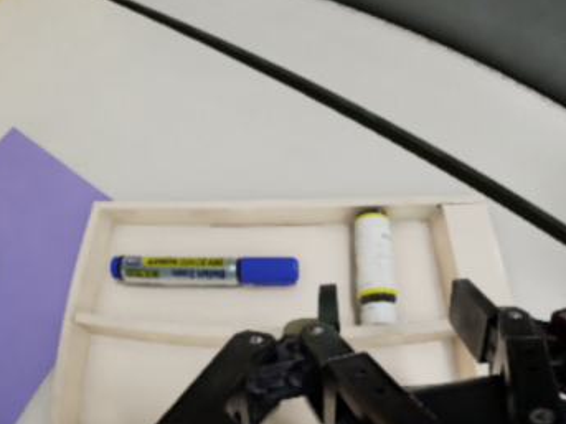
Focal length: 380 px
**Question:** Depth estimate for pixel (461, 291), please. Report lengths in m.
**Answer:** Somewhere near 0.142 m.

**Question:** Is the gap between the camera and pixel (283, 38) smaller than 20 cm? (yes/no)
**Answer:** No.

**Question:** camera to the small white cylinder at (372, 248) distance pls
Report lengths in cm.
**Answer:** That's 23.5 cm.

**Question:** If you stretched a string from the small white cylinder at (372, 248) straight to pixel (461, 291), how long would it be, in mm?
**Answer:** About 95 mm, straight-line.

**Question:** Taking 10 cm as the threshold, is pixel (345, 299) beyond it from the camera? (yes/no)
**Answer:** Yes.

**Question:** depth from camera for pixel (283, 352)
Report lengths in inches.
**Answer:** Pixel (283, 352) sits about 4.5 in away.

